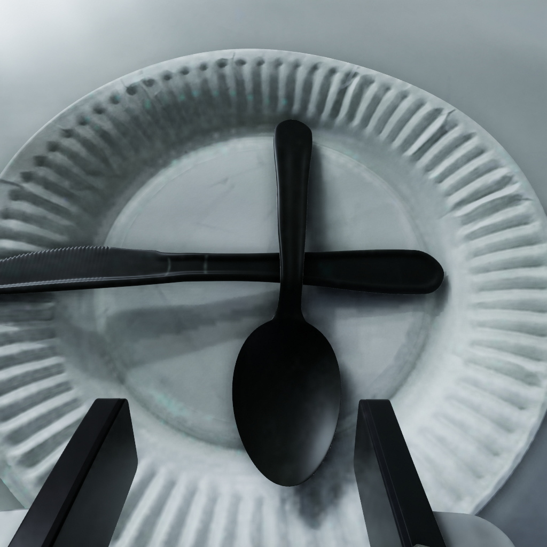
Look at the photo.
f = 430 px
The left/right displacement of the black knife at (23, 267) relative to the tool tip is 8.7 cm left.
The left/right displacement of point (25, 45) relative to the tool tip is 13.1 cm left.
The left/right displacement of point (90, 306) relative to the tool tip is 6.7 cm left.
The left/right displacement of the black spoon at (299, 413) relative to the tool tip is 1.6 cm right.
